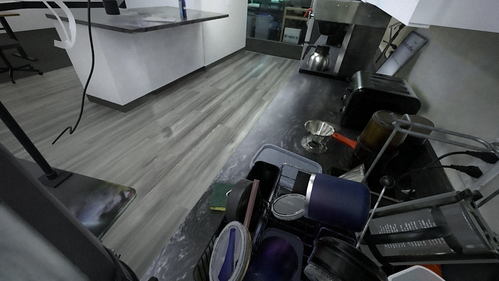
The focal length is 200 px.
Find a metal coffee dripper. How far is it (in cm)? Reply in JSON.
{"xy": [319, 130], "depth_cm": 76.9}
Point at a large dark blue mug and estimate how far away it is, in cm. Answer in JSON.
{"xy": [340, 200], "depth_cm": 33.2}
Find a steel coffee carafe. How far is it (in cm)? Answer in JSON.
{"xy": [316, 60], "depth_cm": 138.4}
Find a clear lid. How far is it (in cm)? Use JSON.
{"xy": [236, 249], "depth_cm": 27.8}
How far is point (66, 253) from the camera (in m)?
0.10
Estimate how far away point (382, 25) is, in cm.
113.0
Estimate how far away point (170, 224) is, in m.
1.39
